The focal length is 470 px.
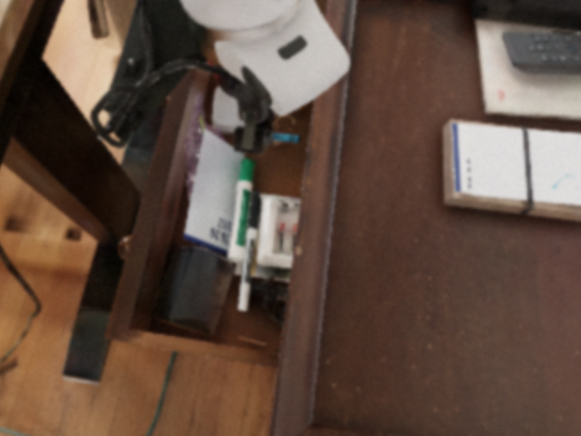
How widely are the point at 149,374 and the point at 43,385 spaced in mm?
218

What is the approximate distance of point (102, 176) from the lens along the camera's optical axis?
0.751 meters

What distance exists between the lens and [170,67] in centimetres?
31.1

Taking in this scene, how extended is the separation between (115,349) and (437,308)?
80.0cm

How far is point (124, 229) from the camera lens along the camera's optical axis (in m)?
0.917

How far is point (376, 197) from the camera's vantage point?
1.444 ft

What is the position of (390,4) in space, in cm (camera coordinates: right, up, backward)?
(10.8, 23.7, -50.8)

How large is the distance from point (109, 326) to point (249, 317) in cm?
14.6

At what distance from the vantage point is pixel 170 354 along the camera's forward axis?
1009 mm

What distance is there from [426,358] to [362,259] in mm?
95

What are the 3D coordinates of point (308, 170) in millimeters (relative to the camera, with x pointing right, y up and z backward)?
(14, 43, -412)

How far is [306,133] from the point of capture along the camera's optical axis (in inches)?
22.61

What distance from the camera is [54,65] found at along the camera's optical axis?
46.90 inches

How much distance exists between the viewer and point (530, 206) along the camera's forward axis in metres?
0.427
